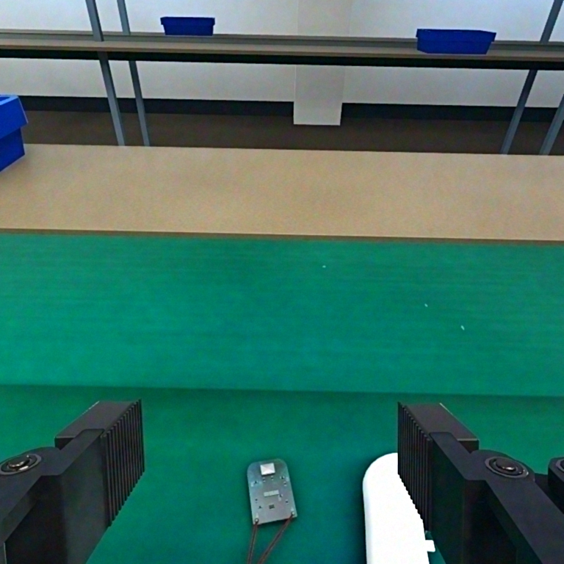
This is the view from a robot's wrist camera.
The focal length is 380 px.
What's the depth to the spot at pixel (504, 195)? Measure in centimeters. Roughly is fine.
56 cm

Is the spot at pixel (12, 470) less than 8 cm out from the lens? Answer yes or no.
yes

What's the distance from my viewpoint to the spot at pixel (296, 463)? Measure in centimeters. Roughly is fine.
24 cm

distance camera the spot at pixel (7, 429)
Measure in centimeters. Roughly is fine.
26 cm

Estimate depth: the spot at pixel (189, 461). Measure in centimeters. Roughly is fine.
24 cm

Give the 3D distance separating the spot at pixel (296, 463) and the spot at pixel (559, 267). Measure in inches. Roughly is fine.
15 in

